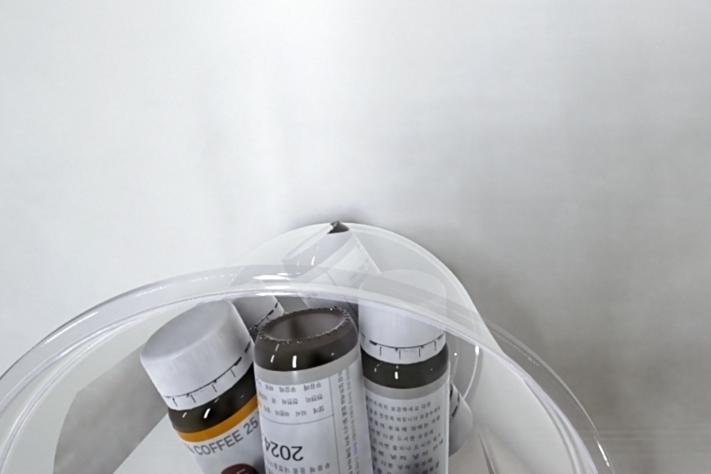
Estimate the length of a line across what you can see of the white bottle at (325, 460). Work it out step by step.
Real span ≈ 2.3 cm
Opposite edges: (265, 467), (370, 456)
Span in the image = √((370 − 265)² + (467 − 456)²) = 106 px
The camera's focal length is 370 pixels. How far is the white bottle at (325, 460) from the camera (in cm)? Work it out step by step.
Distance from the camera = focal length × real span ÷ span in the image = 370 × 2.3 ÷ 106 = 8.0 cm
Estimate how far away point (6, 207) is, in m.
0.128
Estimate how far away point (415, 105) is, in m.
0.120
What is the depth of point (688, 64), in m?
0.116
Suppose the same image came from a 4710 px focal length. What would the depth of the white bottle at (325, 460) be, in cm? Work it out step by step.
Distance from the camera = focal length × real span ÷ span in the image = 4710 × 2.3 ÷ 106 = 102.2 cm
